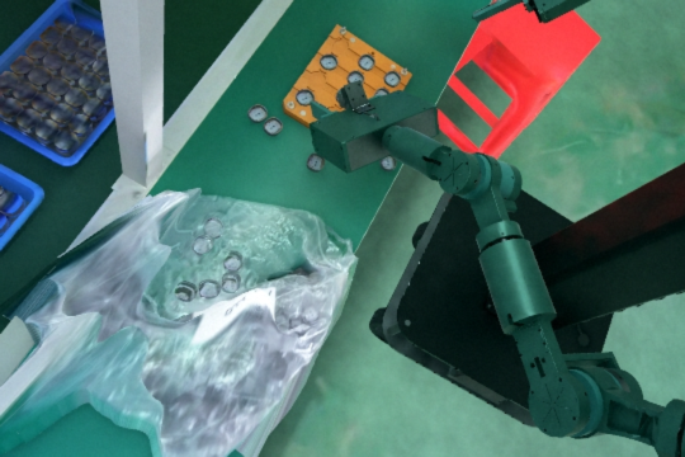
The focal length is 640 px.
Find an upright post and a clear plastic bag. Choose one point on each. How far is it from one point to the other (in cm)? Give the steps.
Upright post: at (137, 23), depth ≈ 53.6 cm
Clear plastic bag: at (201, 347), depth ≈ 80.6 cm
Difference in the image plane ≈ 32.3 cm
Depth difference = 80.6 − 53.6 = 27.0 cm
Straight-line distance = √(difference in the image plane² + depth difference²) = √(32.3² + 27.0²) = 42.1 cm
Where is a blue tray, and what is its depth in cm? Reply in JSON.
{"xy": [95, 19], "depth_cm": 94.2}
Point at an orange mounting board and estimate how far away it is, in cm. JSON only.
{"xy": [317, 83], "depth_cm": 101.6}
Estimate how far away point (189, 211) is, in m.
0.875
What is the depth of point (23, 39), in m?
0.890
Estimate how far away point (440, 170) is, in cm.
74.9
